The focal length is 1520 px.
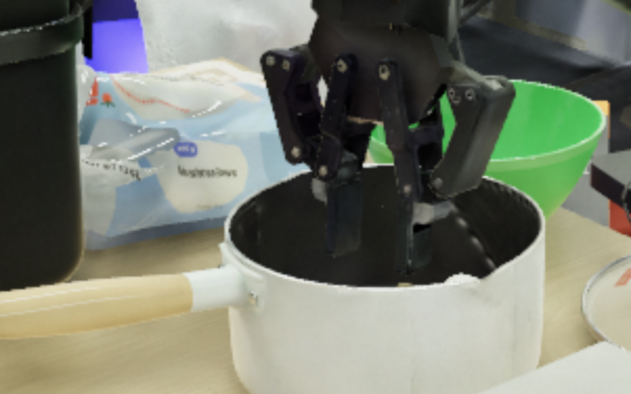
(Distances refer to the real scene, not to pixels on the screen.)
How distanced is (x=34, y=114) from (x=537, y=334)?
29.7 centimetres

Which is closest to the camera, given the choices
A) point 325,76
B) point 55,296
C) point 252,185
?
point 55,296

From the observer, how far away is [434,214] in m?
0.730

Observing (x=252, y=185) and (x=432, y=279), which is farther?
(x=252, y=185)

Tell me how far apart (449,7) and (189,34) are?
769mm

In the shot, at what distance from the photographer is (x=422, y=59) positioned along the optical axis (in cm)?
71.1

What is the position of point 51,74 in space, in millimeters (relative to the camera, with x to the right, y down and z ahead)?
(-142, -66, 837)

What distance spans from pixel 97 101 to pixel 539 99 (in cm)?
29.0

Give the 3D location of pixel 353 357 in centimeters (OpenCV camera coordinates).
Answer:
(1.8, 7.5, 71.9)

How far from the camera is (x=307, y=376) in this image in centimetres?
73.2

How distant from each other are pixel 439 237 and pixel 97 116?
0.789 ft

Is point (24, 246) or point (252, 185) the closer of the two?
point (24, 246)

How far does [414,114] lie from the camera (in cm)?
72.3

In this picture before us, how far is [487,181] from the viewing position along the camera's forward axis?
82.8 centimetres

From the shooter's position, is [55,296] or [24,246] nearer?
[55,296]

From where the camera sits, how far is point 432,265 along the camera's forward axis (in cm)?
86.8

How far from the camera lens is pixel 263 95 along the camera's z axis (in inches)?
40.41

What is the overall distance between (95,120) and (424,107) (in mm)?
304

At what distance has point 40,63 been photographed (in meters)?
0.830

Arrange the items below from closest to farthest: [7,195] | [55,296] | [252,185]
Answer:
[55,296]
[7,195]
[252,185]

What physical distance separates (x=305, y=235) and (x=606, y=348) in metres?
0.219

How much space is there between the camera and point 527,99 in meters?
1.017

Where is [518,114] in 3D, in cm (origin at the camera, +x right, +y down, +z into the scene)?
(13.7, -5.6, 102.0)
